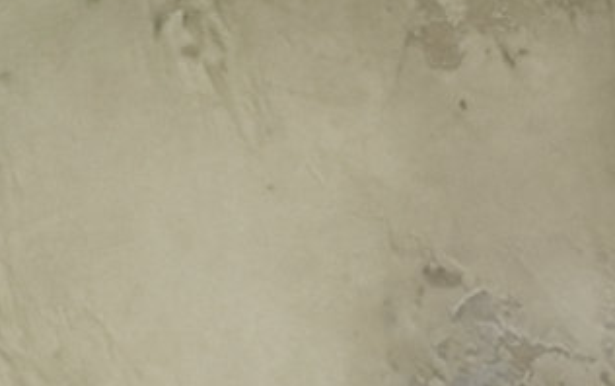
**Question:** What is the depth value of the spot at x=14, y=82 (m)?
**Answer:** ~0.22 meters

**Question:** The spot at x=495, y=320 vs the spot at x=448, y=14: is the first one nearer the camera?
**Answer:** yep

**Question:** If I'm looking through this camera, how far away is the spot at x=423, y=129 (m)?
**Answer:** ~0.22 meters

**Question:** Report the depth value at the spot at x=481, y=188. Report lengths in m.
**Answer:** ~0.21 meters

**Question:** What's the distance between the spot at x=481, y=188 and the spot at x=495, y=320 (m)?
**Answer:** ~0.04 meters

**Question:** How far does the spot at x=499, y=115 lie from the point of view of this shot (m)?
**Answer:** ~0.22 meters

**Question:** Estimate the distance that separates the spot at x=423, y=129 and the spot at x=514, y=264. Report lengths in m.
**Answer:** ~0.05 meters

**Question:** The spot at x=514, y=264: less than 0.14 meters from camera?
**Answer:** nope

